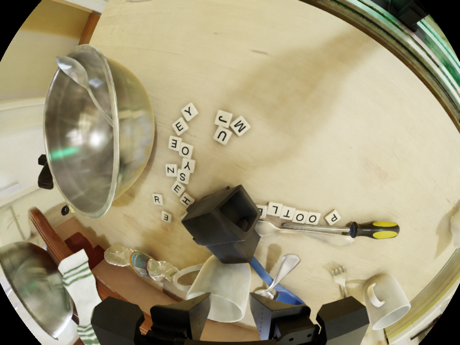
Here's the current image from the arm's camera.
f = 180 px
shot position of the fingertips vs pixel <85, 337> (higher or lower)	higher
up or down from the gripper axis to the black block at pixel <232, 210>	up
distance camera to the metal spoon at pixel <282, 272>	21.8 centimetres
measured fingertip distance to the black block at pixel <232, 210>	10.0 centimetres
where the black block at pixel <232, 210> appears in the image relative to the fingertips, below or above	above
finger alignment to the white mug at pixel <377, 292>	right 26.7 centimetres / down 8.4 centimetres
